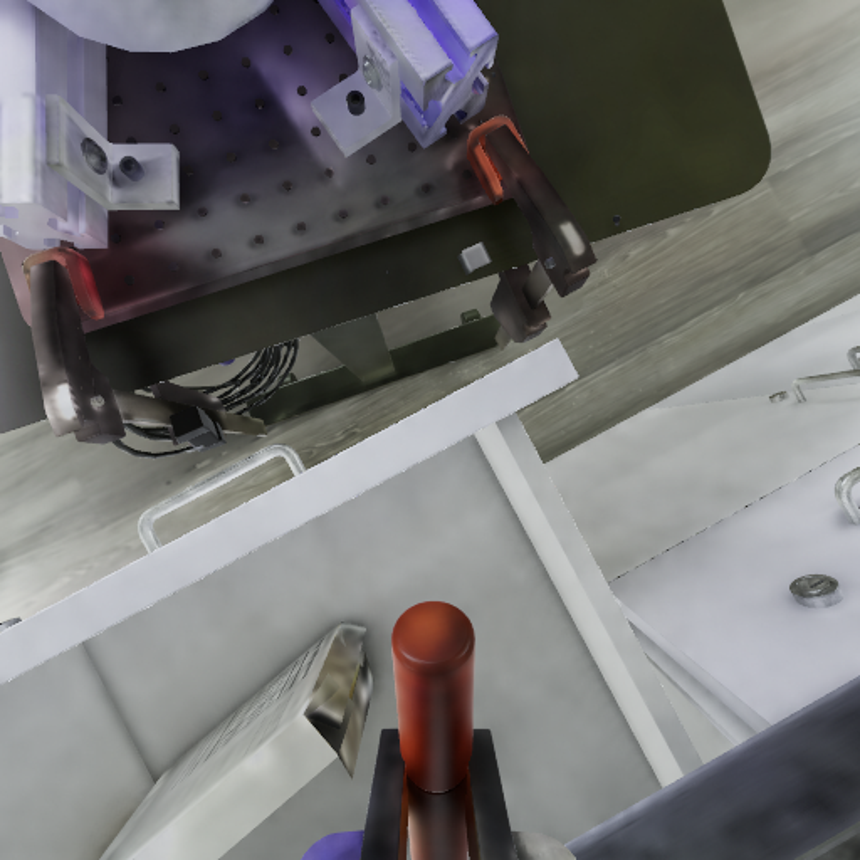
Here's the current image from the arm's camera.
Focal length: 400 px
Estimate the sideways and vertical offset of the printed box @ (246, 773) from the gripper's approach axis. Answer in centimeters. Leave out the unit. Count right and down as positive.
-9.3, 7.8
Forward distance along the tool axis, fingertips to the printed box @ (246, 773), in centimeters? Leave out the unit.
9.2
